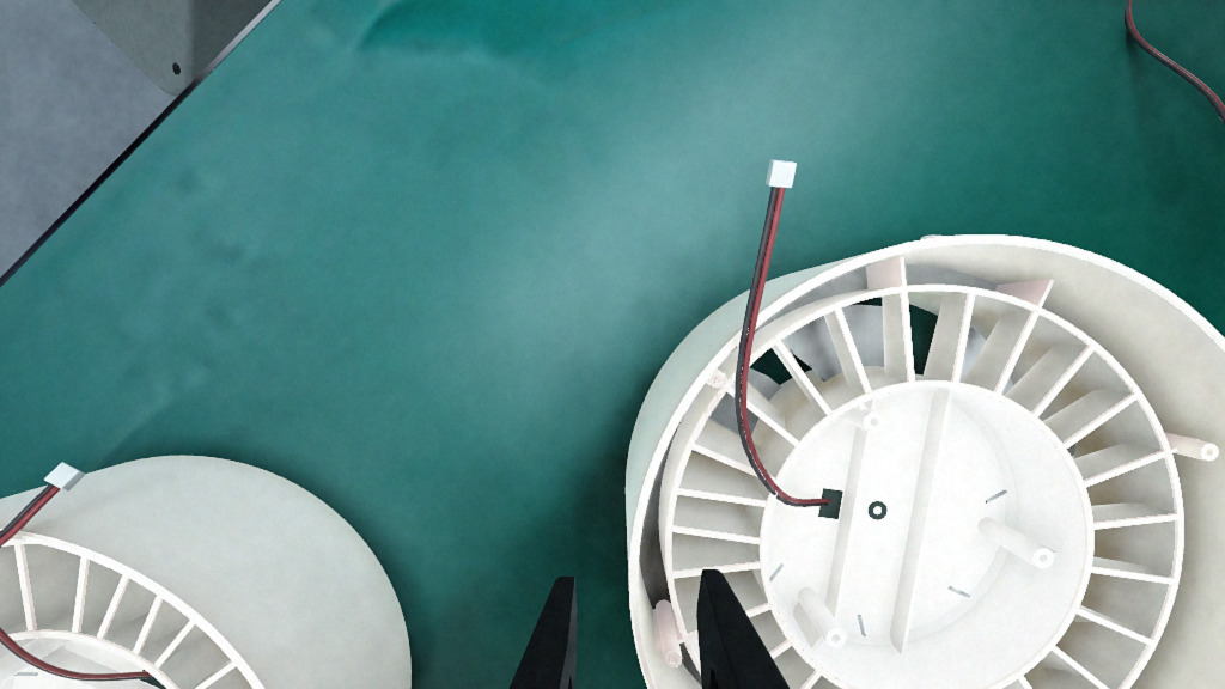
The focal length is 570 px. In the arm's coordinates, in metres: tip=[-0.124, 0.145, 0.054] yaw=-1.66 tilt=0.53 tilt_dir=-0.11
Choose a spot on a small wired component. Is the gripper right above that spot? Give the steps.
Small wired component: pixel (1216, 104)
Spot straight below the gripper: (634, 568)
Offset right in the image ≈ 0.157 m
Offset up in the image ≈ 0.107 m
Image right, in the arm's axes = (cos(yaw), sin(yaw)) = (cos(-1.66), sin(-1.66)) = (-0.089, -0.996)
Image up, in the arm's axes = (-sin(yaw), cos(yaw)) = (0.996, -0.089)
Move = offset right * image right + offset up * image up = 0.157 * (-0.089, -0.996) + 0.107 * (0.996, -0.089) = (0.093, -0.166) m
Target = tip + move = (-0.124, 0.145) + (0.093, -0.166) = (-0.031, -0.021) m
Distance to move = sqrt(0.093^2 + (-0.166)^2) = 0.190 m
Lined up (within 0.02 m)? 0.190 >= 0.02, so no
